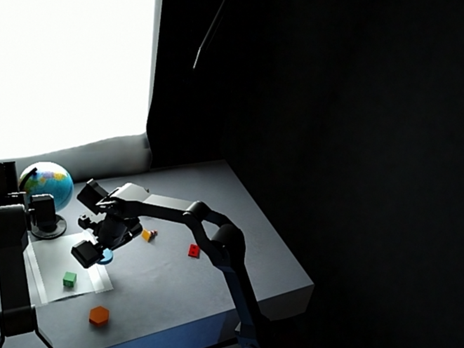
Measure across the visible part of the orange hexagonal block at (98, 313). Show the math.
Physical size ~ 5.1 cm
Edges: (98, 305), (98, 326)
Size in pixels = 326 - 305 = 21 px
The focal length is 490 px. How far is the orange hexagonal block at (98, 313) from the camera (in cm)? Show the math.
Depth = focal length * physical size / size in pixels = 490 * 5.1 / 21 = 119.0 cm
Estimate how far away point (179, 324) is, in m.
1.231
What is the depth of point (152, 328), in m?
1.207
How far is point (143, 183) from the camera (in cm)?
159.4
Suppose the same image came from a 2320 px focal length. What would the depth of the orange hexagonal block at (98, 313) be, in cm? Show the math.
Depth = focal length * physical size / size in pixels = 2320 * 5.1 / 21 = 563.4 cm
